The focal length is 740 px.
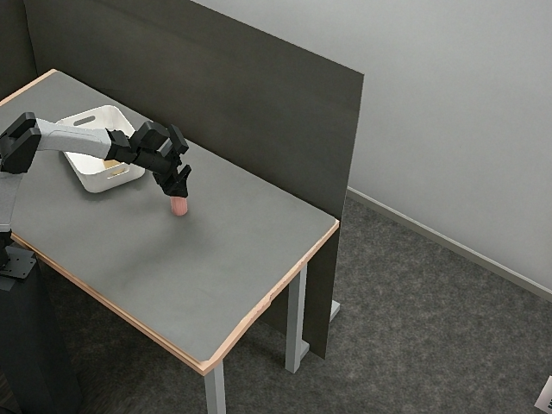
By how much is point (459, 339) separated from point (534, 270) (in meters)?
0.416

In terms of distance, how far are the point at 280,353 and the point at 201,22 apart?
49.96 inches

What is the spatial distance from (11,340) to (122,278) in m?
0.426

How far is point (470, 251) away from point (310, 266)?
0.920 meters

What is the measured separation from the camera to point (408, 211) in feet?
10.291

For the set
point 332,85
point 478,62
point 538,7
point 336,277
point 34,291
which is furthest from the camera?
point 336,277

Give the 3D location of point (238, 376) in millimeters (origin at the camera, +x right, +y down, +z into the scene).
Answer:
(-135, 609, 2662)

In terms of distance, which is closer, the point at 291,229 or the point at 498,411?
the point at 291,229

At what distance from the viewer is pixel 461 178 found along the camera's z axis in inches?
111.99

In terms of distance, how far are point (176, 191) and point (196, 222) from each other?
13.4cm

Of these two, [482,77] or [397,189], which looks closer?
[482,77]

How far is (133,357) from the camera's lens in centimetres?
270.9

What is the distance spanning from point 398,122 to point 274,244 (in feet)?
3.429

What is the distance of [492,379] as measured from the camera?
2673 mm

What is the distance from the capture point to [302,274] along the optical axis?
227.7 centimetres

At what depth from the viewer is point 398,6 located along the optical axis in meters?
2.564

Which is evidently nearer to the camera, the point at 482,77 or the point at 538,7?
the point at 538,7

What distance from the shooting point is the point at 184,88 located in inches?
89.65

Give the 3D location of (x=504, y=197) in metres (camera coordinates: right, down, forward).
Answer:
(0.852, -0.037, 2.767)

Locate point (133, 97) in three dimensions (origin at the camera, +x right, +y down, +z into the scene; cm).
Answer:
(-47.7, -36.5, 247.5)

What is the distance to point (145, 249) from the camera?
2.034 metres

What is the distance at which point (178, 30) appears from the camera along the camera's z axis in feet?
7.021

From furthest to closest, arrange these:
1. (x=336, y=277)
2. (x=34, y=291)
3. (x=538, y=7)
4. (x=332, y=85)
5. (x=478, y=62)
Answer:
1. (x=336, y=277)
2. (x=478, y=62)
3. (x=538, y=7)
4. (x=34, y=291)
5. (x=332, y=85)
